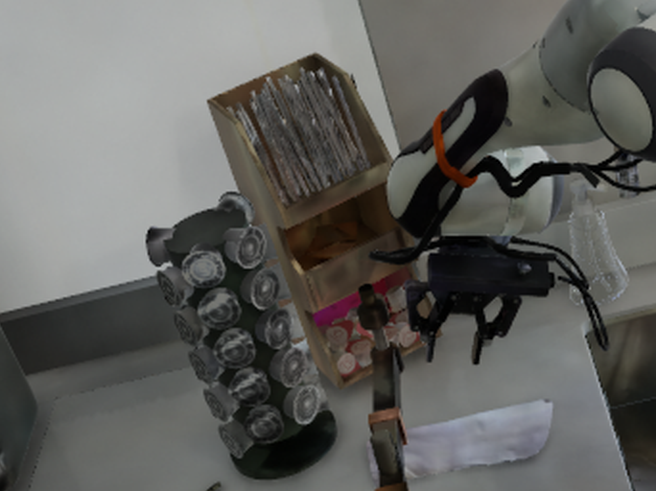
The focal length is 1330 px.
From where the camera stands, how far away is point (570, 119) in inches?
45.76

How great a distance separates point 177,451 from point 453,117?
2.539 ft

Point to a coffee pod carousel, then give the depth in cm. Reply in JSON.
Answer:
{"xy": [248, 388], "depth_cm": 164.9}

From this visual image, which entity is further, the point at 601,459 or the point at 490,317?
the point at 490,317

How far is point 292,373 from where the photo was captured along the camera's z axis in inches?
65.57

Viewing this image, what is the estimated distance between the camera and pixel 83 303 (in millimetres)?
2058

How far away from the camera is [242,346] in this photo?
1.619 metres

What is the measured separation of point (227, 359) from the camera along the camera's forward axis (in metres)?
1.629

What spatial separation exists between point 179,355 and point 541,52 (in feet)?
3.410

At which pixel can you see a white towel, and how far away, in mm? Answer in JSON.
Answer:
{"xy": [499, 434], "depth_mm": 1662}

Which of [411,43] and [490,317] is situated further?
[490,317]

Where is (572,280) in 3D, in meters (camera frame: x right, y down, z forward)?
(0.273, 0.040, 1.467)

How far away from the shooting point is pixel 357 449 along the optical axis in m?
1.724

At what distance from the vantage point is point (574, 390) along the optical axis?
5.580 ft

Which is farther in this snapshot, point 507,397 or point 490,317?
point 490,317

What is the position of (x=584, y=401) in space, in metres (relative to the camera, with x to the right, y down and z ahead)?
(0.327, 0.200, 1.675)

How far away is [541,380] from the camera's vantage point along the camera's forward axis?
173.8cm

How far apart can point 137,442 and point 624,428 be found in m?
0.686

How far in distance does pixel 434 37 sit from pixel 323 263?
0.334m
